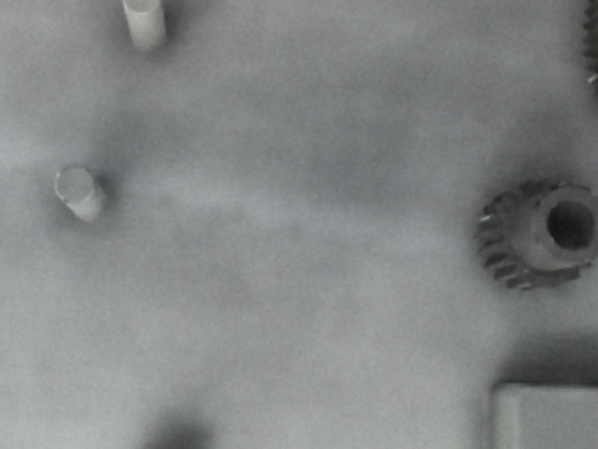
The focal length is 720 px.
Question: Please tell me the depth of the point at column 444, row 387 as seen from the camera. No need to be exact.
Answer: 16 centimeters

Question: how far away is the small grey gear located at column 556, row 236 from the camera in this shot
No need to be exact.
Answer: 16 centimeters

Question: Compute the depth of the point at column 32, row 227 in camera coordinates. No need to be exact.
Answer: 15 centimeters

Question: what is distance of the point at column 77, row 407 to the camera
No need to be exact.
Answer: 15 centimeters

